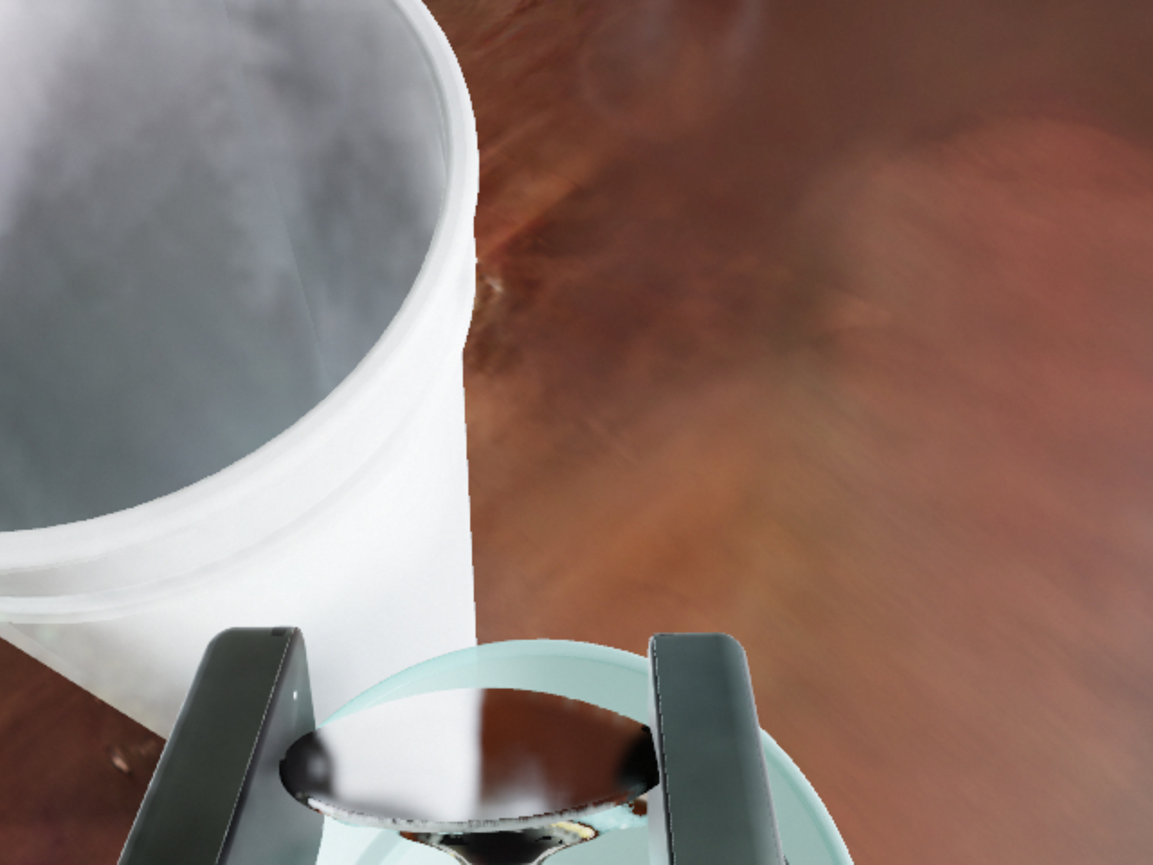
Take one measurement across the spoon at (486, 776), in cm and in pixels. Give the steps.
True span ≈ 2.4 cm
Edge pixels: (279, 776), (658, 776)
Apparent span = 658 - 279 = 379 px
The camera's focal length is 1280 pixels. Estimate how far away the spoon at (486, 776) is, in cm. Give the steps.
Distance from the camera = focal length * true span / apparent span = 1280 * 2.4 / 379 = 8.1 cm
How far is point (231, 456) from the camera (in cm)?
27.4
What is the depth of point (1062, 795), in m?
0.31
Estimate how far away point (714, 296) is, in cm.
36.9
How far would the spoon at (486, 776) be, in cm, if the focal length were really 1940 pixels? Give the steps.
Distance from the camera = focal length * true span / apparent span = 1940 * 2.4 / 379 = 12.3 cm
